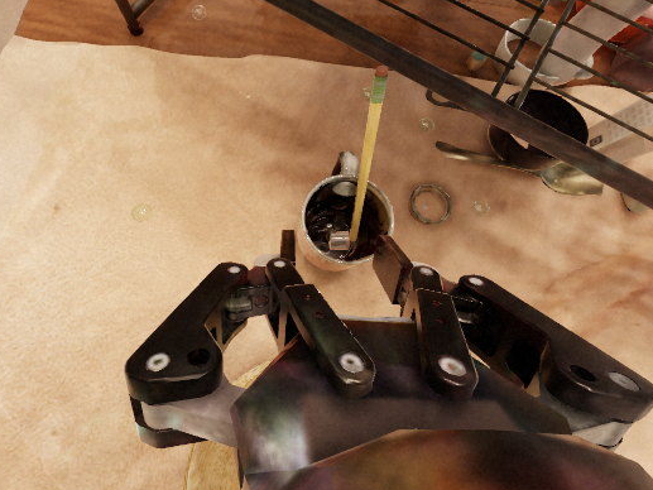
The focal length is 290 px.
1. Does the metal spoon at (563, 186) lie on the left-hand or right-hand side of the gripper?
right
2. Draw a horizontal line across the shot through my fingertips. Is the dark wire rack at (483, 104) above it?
yes
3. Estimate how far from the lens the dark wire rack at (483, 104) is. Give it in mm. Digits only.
196
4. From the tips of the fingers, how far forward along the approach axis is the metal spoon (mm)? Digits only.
172
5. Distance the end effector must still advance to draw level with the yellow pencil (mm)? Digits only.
51
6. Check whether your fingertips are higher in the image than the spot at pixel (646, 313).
yes
